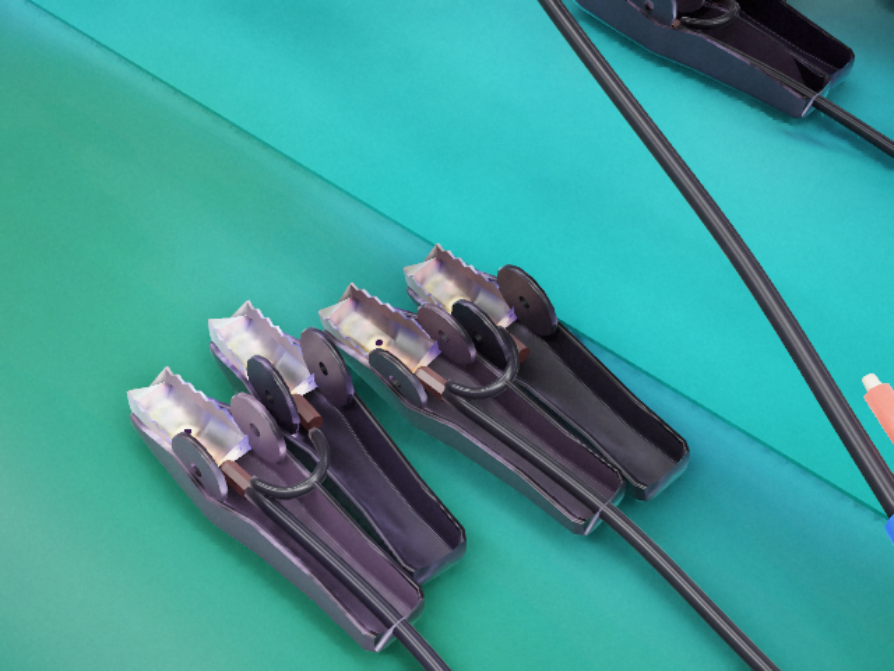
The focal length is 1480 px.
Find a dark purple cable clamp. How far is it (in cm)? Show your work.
Pixel: (379, 552)
Edge pixels: (258, 556), (393, 441)
Size in pixels = sqrt((393 - 258)**2 + (556 - 441)**2) = 177 px
Actual size ~ 5.3 cm
Distance = focal length * actual size / size in pixels = 1480 * 5.3 / 177 = 44.3 cm
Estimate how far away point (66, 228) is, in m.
0.54
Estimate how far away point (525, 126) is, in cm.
58.2
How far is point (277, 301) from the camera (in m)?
0.52
